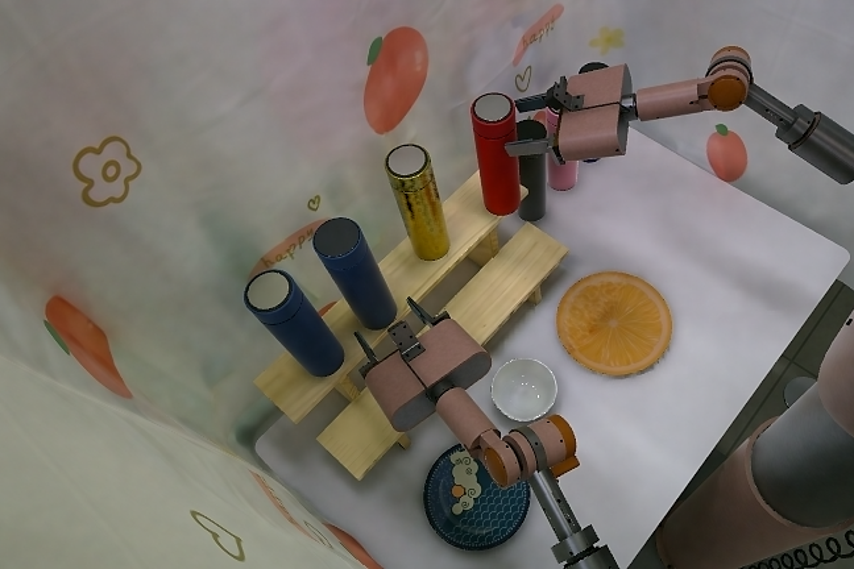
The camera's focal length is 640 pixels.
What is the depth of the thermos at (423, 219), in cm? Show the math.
True size ≈ 6.2 cm
Edge pixels: (404, 224), (444, 214)
Size in the image = √((444 − 404)² + (224 − 214)²) = 41 px
Depth = focal length × true size ÷ size in the image = 640 × 6.2 ÷ 41 = 96.8 cm
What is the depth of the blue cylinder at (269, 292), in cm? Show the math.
True size ≈ 6.9 cm
Edge pixels: (253, 276), (293, 316)
Size in the image = √((293 − 253)² + (316 − 276)²) = 57 px
Depth = focal length × true size ÷ size in the image = 640 × 6.9 ÷ 57 = 77.5 cm
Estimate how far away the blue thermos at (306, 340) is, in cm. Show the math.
True size ≈ 6.3 cm
Edge pixels: (290, 353), (326, 324)
Size in the image = √((326 − 290)² + (353 − 324)²) = 46 px
Depth = focal length × true size ÷ size in the image = 640 × 6.3 ÷ 46 = 87.7 cm
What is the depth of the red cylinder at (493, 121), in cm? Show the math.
True size ≈ 7.0 cm
Edge pixels: (491, 92), (495, 139)
Size in the image = √((495 − 491)² + (139 − 92)²) = 47 px
Depth = focal length × true size ÷ size in the image = 640 × 7.0 ÷ 47 = 95.3 cm
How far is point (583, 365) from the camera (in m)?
1.12
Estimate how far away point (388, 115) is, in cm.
94.0
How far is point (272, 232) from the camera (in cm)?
88.5
